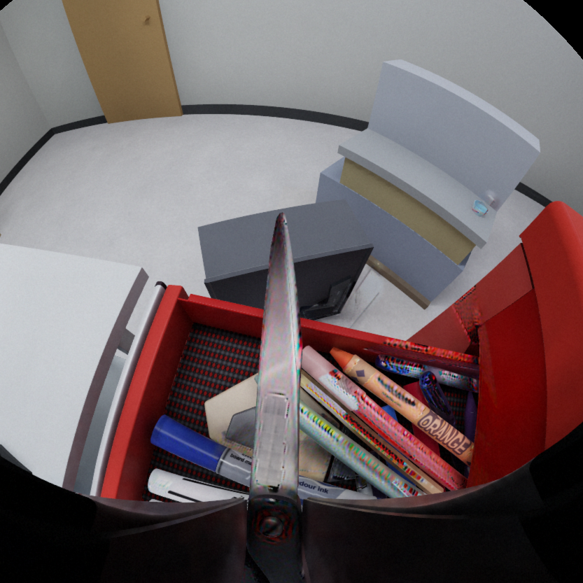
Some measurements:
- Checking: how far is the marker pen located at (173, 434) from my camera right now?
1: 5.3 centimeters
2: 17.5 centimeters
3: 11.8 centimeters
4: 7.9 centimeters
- 3
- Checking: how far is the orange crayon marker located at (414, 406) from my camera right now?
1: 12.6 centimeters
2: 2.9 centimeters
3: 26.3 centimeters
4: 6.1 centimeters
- 1
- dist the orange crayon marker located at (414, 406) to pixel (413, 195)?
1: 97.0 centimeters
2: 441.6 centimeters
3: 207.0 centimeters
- 1
